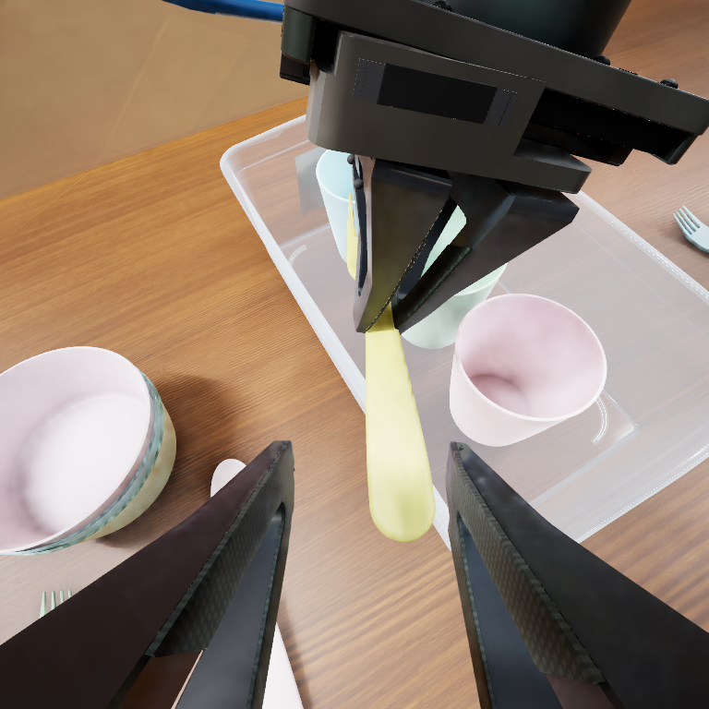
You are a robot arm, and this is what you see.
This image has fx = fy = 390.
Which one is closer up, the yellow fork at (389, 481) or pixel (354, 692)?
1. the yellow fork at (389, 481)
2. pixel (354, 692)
1
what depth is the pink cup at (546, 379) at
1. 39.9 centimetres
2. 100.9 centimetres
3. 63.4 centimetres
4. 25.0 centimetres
4
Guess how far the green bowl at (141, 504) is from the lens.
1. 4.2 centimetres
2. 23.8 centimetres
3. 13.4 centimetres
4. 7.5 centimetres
2
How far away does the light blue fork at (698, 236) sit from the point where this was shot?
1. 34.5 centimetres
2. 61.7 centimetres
1
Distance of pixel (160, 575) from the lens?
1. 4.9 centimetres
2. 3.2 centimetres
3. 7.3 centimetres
1
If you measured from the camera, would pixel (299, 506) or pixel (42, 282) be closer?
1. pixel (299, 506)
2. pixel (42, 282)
1
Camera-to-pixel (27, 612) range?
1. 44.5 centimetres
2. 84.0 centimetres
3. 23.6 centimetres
3
